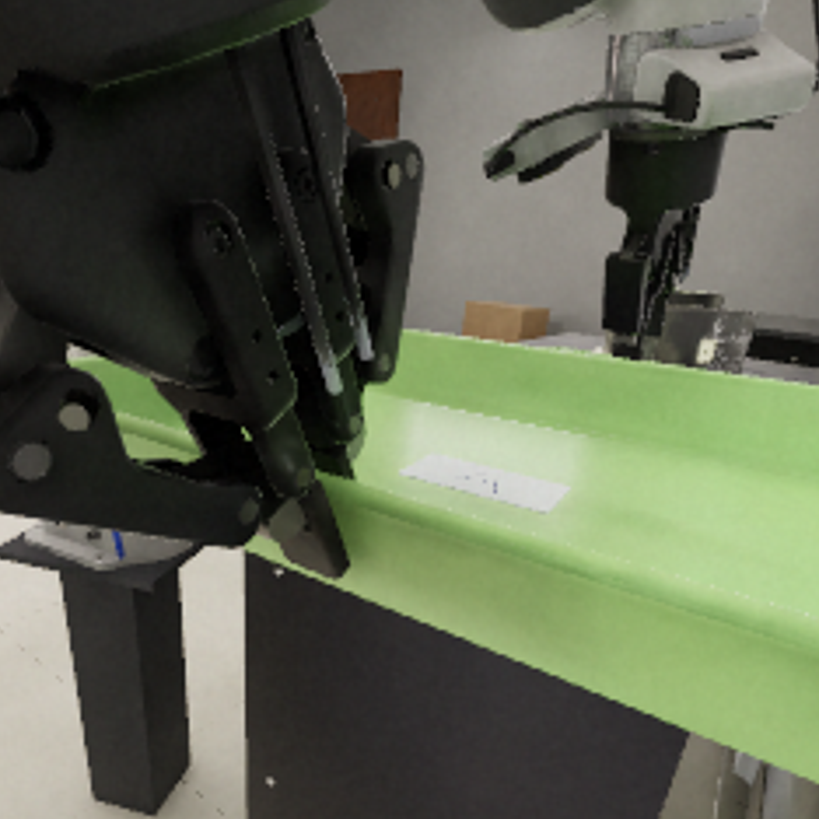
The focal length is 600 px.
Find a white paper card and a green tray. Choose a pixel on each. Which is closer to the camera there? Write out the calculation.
White paper card: pixel (523, 488), depth ≈ 27.5 cm
Green tray: pixel (684, 596), depth ≈ 11.4 cm
Depths: 11.4 < 27.5
Closer to the camera: green tray
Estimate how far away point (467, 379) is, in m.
0.406
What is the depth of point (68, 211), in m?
0.084
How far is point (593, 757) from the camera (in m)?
0.413
